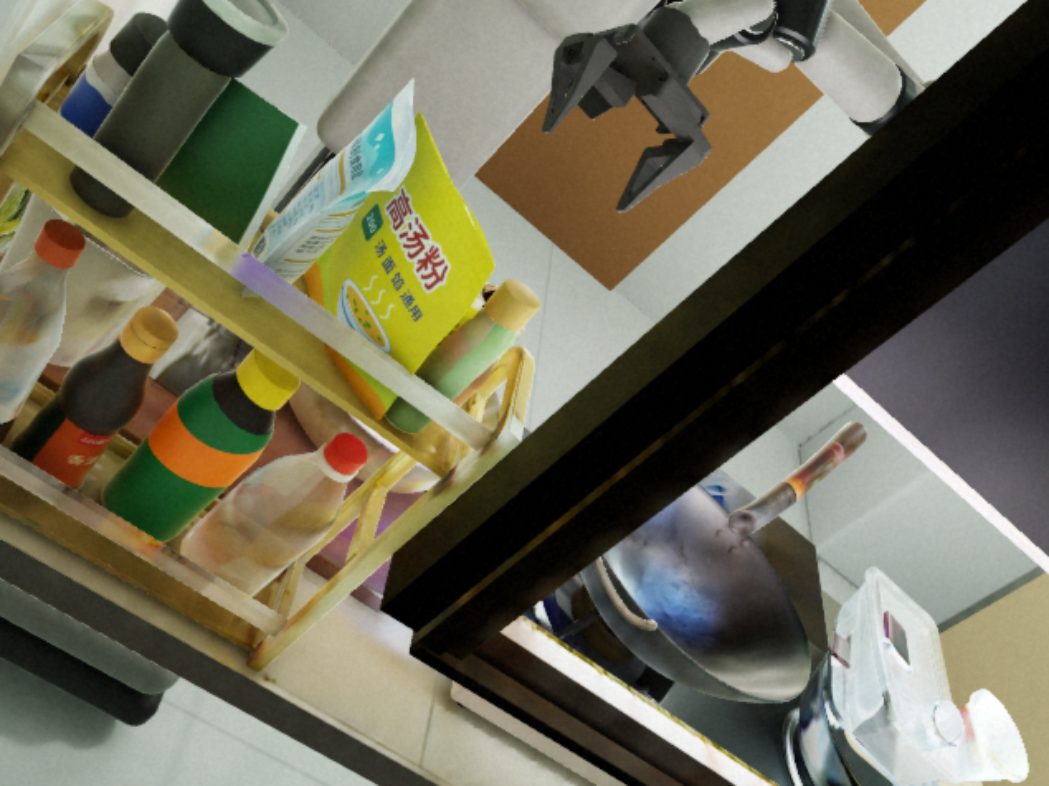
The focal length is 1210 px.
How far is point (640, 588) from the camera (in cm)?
136.7
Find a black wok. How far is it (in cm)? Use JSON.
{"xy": [681, 601], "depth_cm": 138.8}
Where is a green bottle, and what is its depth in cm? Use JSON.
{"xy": [222, 420], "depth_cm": 96.8}
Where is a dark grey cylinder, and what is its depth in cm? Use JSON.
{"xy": [156, 85], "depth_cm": 75.9}
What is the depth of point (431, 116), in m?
1.339
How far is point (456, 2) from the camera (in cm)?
125.6
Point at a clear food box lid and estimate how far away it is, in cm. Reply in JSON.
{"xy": [911, 669], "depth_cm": 134.6}
